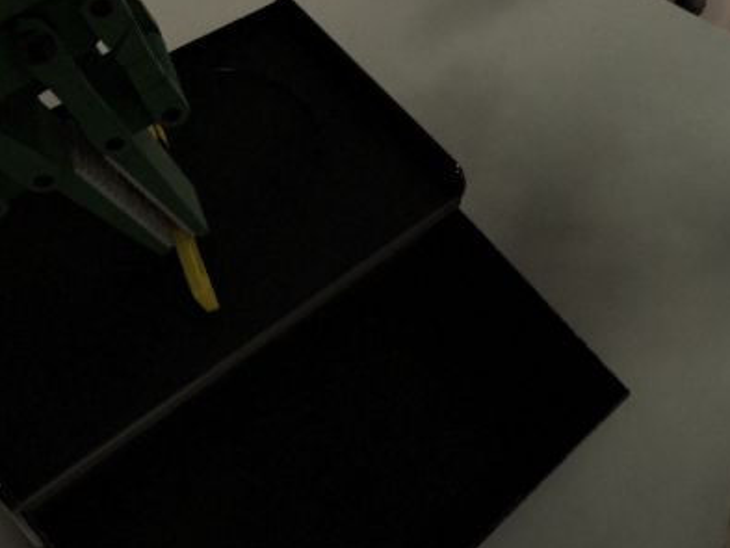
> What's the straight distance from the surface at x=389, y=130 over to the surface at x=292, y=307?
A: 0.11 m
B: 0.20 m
A
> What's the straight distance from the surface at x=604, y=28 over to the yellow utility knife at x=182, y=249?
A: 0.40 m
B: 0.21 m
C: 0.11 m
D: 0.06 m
A
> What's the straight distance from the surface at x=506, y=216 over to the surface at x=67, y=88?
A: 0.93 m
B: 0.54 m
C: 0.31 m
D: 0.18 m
C
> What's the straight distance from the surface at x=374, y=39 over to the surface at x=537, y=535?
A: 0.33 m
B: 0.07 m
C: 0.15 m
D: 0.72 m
A
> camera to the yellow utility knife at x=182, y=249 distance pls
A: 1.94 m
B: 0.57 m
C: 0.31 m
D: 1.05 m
C
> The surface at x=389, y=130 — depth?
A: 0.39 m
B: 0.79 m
A
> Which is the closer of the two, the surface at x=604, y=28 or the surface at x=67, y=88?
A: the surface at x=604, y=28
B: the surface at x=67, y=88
B
